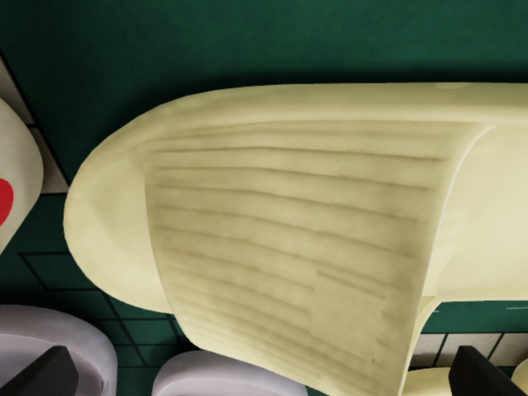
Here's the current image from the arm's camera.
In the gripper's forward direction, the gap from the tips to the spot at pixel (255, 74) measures 65 millimeters.
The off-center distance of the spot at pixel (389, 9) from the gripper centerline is 35 millimeters right.
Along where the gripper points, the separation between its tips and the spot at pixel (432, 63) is 63 millimeters.
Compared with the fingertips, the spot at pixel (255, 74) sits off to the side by 3 millimeters left.
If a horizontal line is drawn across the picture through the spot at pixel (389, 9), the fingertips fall below it.
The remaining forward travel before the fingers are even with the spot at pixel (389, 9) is 61 millimeters.
